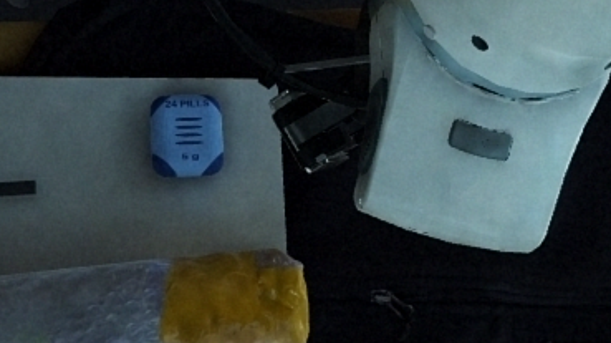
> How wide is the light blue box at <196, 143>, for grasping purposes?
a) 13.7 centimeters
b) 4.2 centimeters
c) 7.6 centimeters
b)
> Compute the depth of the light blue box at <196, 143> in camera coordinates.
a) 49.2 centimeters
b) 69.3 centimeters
b)
